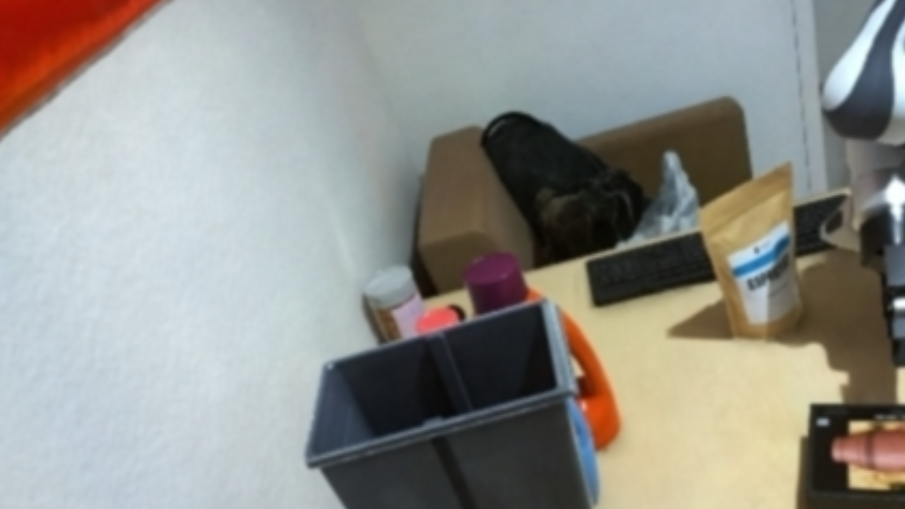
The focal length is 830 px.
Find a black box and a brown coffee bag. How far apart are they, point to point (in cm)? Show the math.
Black box: pixel (863, 488), depth ≈ 87.1 cm
Brown coffee bag: pixel (766, 233), depth ≈ 113.8 cm
Gap across the image ≈ 30.1 cm
Depth gap = 113.8 - 87.1 = 26.7 cm
Total distance = √(gap across the image² + depth gap²) = √(30.1² + 26.7²) = 40.2 cm
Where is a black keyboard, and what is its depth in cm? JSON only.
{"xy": [665, 267], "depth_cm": 137.8}
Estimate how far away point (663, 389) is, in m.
1.17
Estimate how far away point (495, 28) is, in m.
2.05
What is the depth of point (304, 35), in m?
1.54
